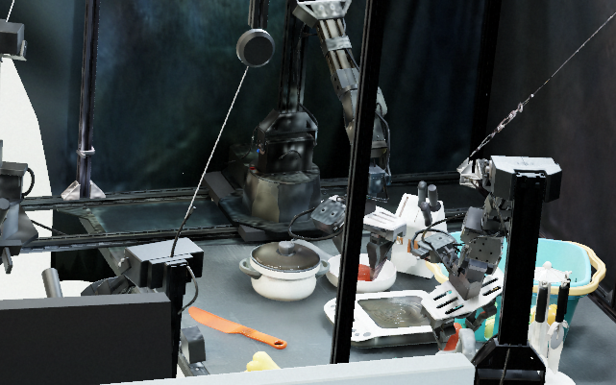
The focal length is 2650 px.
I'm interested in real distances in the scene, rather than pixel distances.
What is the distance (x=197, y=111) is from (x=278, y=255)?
443mm

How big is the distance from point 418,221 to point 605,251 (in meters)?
0.32

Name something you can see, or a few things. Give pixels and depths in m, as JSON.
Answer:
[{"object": "lidded pot", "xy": [280, 260], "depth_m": 4.321}, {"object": "toy kitchen utensil", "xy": [541, 318], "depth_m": 4.033}, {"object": "toy knife", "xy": [234, 328], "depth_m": 4.217}]

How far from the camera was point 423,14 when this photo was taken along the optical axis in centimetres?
472.6

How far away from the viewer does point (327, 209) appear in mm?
4276

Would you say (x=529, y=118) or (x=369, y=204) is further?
(x=529, y=118)

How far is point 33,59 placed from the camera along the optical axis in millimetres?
4559

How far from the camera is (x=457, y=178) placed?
15.982ft

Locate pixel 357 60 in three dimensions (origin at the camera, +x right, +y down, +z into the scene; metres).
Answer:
(0.087, -0.237, 4.732)

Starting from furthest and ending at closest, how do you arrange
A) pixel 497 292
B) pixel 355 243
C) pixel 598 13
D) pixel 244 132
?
1. pixel 244 132
2. pixel 598 13
3. pixel 497 292
4. pixel 355 243

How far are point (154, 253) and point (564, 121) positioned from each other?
4.080 feet

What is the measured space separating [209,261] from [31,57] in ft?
1.57

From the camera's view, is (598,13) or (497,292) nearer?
(497,292)

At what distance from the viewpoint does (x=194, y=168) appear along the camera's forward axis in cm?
472.7

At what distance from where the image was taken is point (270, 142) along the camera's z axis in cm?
454.2

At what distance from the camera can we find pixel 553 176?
366.3 centimetres

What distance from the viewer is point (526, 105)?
4.70m

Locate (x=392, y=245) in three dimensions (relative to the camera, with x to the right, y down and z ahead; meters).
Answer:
(0.139, 0.087, 4.363)
